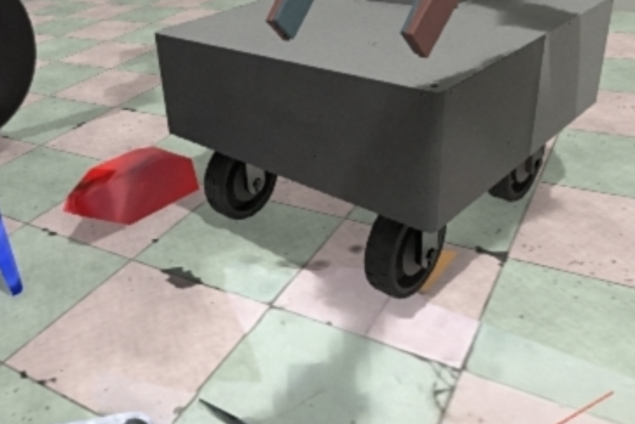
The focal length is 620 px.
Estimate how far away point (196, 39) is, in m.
1.022
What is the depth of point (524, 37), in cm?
87.0
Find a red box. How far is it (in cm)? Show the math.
Location: (147, 171)
Edges: (115, 157), (142, 219)
Size in pixels = sqrt((142 - 115)^2 + (219 - 157)^2) = 68 px
Physical size: about 13.9 cm
Depth = focal length * physical size / size in pixels = 620 * 13.9 / 68 = 126.7 cm
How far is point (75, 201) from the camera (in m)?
1.140
